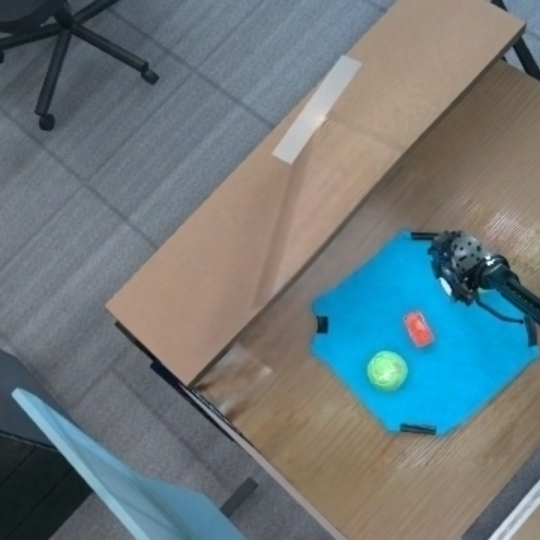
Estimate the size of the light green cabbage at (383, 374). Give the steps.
Real size ≈ 6.2 cm
Edge pixels: (373, 384), (401, 357)
Apparent size = √((401 − 373)² + (384 − 357)²) = 39 px
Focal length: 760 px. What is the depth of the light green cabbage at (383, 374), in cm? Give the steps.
Distance = focal length × real size / apparent size = 760 × 6.2 / 39 = 120.8 cm
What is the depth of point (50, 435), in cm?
122.4
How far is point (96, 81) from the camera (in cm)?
248.7
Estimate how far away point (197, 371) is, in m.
1.160
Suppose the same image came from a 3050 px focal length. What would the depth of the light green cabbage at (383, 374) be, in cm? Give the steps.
Distance = focal length × real size / apparent size = 3050 × 6.2 / 39 = 484.9 cm
